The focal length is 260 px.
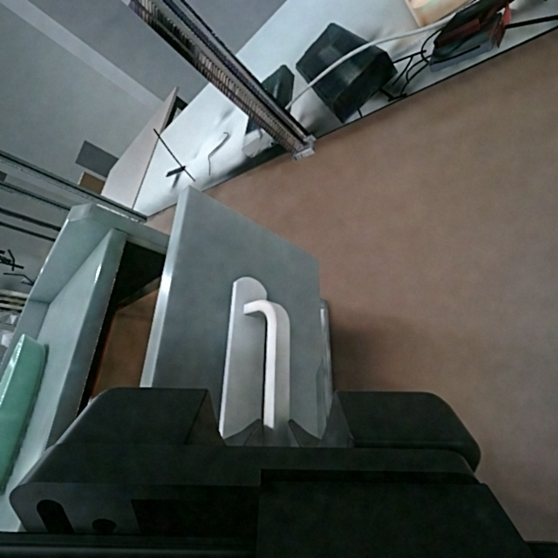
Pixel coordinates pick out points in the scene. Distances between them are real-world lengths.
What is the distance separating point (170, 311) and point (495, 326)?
1.082 ft

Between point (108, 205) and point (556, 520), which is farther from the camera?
point (108, 205)

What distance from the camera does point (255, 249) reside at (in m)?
0.208

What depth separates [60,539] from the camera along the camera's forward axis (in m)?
0.032

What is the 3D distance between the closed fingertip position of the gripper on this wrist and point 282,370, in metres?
0.030

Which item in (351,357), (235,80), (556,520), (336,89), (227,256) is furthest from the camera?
(336,89)

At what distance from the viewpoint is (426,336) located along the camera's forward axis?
0.331 metres

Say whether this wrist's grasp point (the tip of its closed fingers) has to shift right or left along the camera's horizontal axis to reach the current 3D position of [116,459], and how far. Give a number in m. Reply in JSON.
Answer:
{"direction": "left", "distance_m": 0.018}

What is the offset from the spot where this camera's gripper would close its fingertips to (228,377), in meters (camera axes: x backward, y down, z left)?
(-0.011, -0.022, 0.026)

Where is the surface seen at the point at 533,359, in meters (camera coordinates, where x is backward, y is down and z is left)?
(-0.260, 0.079, -0.250)

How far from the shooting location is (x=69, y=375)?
0.605ft

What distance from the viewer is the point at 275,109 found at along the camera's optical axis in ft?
1.779

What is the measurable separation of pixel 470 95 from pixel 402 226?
0.675ft

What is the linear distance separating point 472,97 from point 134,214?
4.892 feet

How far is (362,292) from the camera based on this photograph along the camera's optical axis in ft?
1.353

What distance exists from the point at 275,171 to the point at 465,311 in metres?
0.544

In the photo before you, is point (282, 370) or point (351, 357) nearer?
point (282, 370)

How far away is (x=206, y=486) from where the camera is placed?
32mm

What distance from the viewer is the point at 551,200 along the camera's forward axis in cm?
28.6

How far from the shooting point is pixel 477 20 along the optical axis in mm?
373

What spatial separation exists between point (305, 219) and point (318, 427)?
1.256 ft

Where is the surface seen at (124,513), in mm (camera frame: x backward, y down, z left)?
(-34, 30, 20)

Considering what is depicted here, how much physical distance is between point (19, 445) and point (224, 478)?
32.1cm

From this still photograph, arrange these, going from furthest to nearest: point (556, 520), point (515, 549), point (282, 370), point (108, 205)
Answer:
1. point (108, 205)
2. point (556, 520)
3. point (282, 370)
4. point (515, 549)

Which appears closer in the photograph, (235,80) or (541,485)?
(541,485)

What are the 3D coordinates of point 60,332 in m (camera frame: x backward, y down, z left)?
(-0.261, 0.053, 0.216)

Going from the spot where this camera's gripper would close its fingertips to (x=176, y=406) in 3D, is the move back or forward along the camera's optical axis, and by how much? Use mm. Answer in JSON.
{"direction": "back", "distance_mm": 102}
